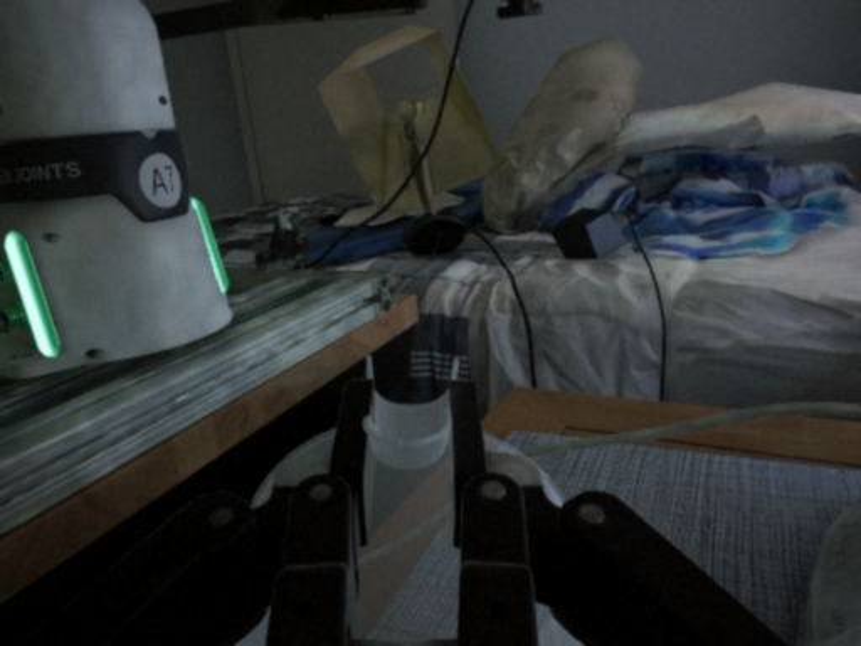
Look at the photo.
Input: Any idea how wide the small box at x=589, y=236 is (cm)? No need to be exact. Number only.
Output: 10
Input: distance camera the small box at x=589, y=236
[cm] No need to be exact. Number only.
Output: 110
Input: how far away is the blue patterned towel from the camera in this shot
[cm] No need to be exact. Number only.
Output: 114
